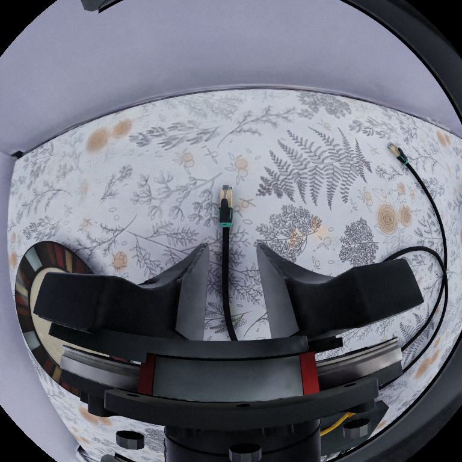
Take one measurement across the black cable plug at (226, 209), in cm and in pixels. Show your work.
True size: about 3.9 cm
Opposite edges: (226, 184), (226, 226)
Apparent size = 226 - 184 = 42 px
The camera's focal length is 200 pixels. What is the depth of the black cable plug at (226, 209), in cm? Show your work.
Depth = focal length * true size / apparent size = 200 * 3.9 / 42 = 18.6 cm
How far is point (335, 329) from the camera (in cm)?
4.2
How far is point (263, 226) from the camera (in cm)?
19.5
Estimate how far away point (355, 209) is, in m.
0.196
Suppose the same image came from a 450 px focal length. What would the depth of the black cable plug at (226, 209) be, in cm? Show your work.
Depth = focal length * true size / apparent size = 450 * 3.9 / 42 = 41.8 cm
